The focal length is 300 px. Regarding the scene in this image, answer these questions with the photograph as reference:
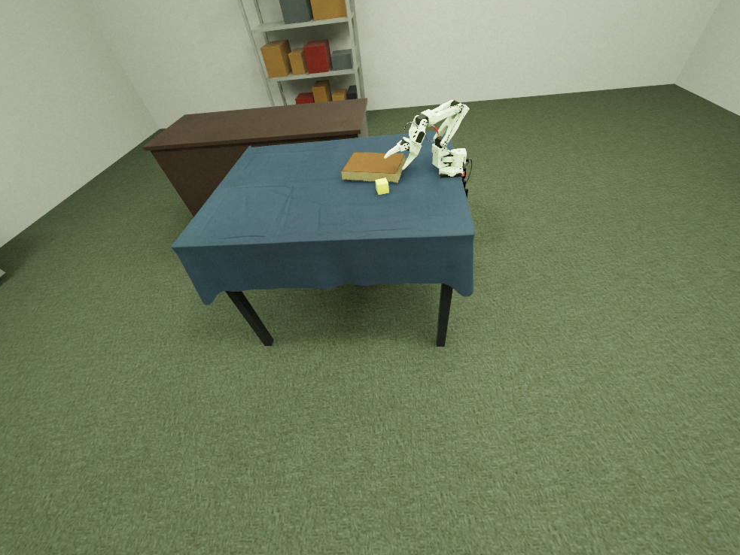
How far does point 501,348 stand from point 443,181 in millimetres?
841

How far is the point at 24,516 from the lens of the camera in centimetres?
118.1

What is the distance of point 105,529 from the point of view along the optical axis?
1121mm

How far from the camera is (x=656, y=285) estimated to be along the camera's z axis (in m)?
1.561

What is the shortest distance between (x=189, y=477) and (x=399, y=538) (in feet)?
2.778

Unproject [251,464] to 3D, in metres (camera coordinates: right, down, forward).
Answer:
(-0.473, 0.749, 1.210)

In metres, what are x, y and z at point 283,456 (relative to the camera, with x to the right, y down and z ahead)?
(-0.349, 0.721, 1.216)

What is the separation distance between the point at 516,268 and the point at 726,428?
3.321 feet

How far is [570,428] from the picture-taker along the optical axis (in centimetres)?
116.2

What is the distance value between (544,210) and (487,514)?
186.4cm

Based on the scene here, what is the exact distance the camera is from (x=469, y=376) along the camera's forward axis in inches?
53.07

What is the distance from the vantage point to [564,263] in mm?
1734

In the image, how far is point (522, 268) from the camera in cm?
174.3

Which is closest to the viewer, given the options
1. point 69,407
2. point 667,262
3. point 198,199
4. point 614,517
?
point 614,517

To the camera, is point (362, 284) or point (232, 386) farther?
point (232, 386)

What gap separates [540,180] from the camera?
2337 mm

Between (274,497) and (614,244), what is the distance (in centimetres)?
221.4

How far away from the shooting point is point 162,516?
1.127 m

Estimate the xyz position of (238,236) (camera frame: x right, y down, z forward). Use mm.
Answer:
(-446, -141, 1024)

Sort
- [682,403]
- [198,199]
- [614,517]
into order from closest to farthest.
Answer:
[614,517] < [682,403] < [198,199]

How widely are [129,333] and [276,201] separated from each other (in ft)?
4.384

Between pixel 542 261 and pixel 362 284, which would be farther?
pixel 542 261

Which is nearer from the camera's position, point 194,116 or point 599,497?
point 599,497
